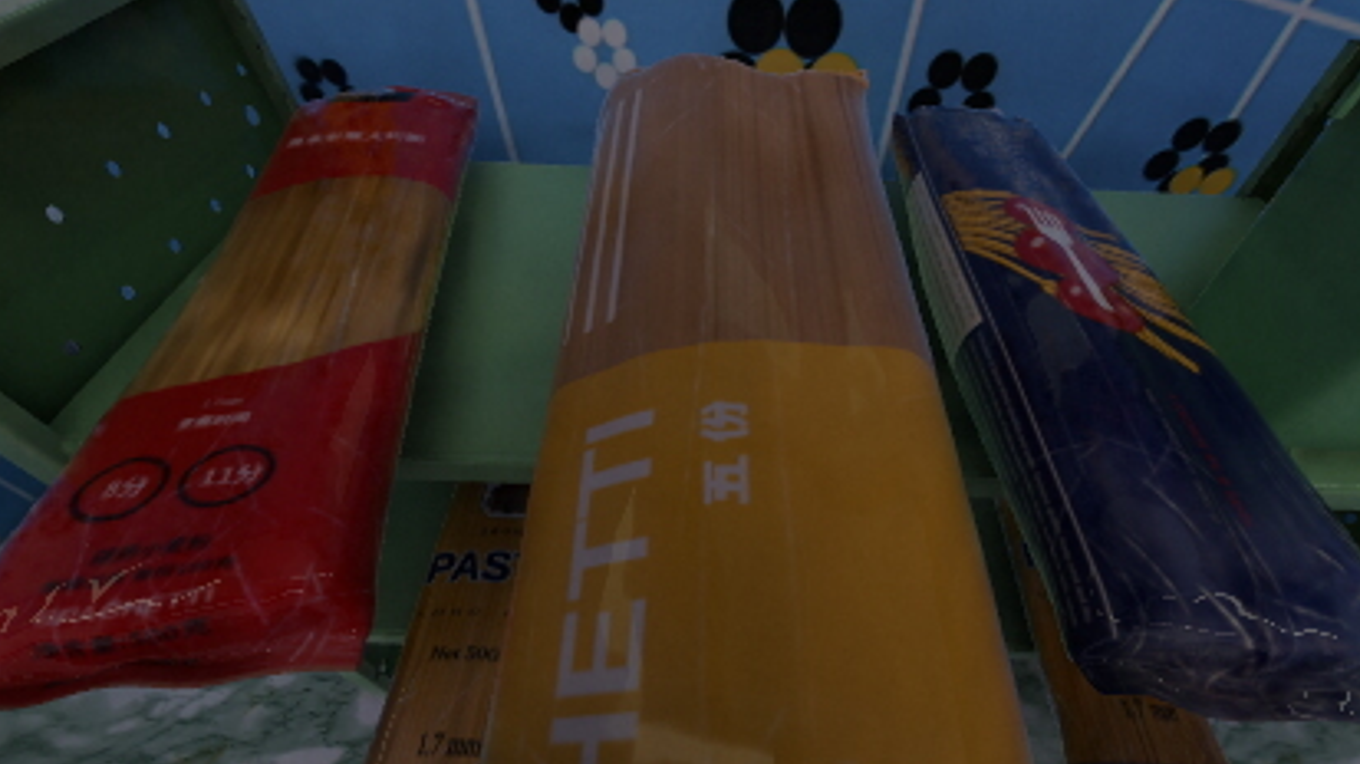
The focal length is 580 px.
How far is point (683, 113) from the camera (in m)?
0.146
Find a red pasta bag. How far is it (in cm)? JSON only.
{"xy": [294, 429], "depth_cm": 14.7}
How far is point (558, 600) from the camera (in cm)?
9.2
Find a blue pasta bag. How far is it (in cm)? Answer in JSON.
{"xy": [1239, 554], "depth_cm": 12.4}
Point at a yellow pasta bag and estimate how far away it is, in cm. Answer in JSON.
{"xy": [851, 736], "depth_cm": 7.0}
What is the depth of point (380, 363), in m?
0.167
